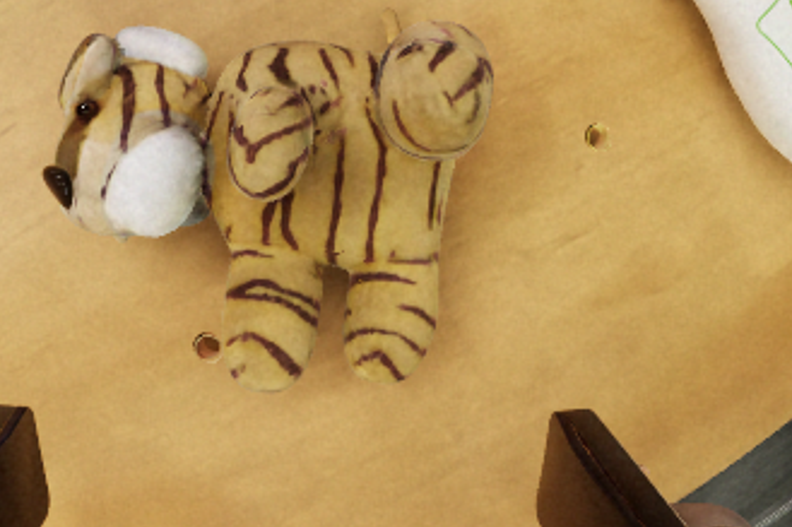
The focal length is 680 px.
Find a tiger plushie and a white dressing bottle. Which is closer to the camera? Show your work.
Tiger plushie: at (287, 174), depth ≈ 14.2 cm
White dressing bottle: at (790, 37), depth ≈ 18.6 cm
Depths: 14.2 < 18.6
Answer: tiger plushie
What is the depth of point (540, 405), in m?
0.237
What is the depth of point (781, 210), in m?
0.231
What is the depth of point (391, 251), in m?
0.191
